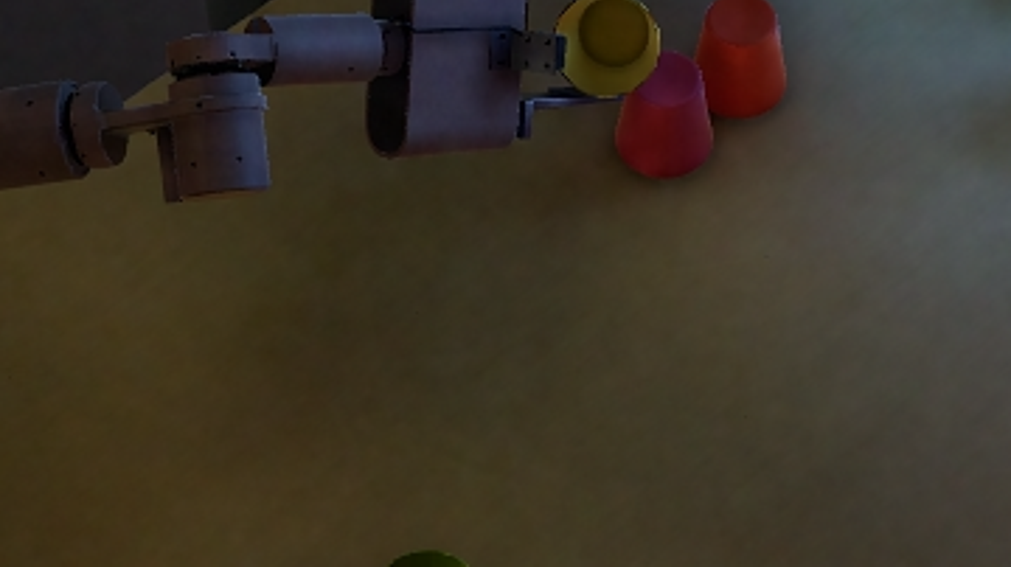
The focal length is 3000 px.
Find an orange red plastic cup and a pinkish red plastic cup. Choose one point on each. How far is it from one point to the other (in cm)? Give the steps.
Orange red plastic cup: pixel (748, 57), depth ≈ 229.6 cm
Pinkish red plastic cup: pixel (655, 133), depth ≈ 227.8 cm
Offset in the image plane ≈ 9.2 cm
Depth offset = 229.6 − 227.8 = 1.8 cm
Total distance = √(offset in the image plane² + depth offset²) = √(9.2² + 1.8²) = 9.4 cm
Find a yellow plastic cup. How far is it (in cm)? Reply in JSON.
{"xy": [608, 37], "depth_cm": 218.6}
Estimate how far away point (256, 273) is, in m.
2.279
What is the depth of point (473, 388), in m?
2.205
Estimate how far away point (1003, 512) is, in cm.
211.8
